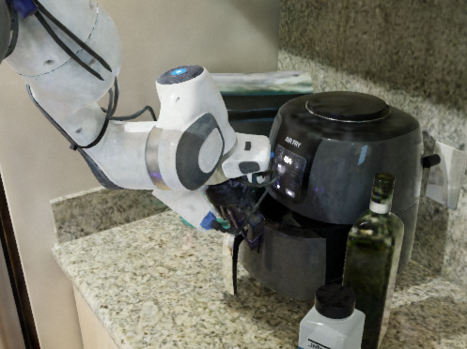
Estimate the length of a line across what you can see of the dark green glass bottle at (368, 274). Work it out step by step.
Physical size ~ 8.7 cm
Edge pixels: (343, 270), (395, 279)
Size in the image = sqrt((395 - 343)**2 + (279 - 270)**2) = 53 px
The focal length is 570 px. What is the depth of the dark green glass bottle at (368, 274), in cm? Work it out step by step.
Distance = focal length * physical size / size in the image = 570 * 8.7 / 53 = 93.6 cm
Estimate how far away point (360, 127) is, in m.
0.957
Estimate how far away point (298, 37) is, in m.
1.291
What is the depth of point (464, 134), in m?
1.001
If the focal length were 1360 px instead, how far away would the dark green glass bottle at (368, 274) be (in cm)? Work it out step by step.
Distance = focal length * physical size / size in the image = 1360 * 8.7 / 53 = 223.2 cm
